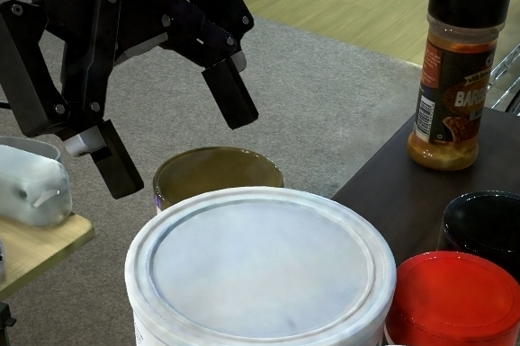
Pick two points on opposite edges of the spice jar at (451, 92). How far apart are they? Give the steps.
True size ≈ 4.9 cm
Endpoints: (419, 87), (485, 98)
Size in pixels = √((485 − 419)² + (98 − 87)²) = 67 px
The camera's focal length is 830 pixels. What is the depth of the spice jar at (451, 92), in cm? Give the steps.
Depth = focal length × true size ÷ size in pixels = 830 × 4.9 ÷ 67 = 60.7 cm
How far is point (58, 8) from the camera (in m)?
0.392
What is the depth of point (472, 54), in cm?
57.8
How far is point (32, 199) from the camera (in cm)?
113.4
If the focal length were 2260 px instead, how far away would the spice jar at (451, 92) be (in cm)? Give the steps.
Depth = focal length × true size ÷ size in pixels = 2260 × 4.9 ÷ 67 = 165.3 cm
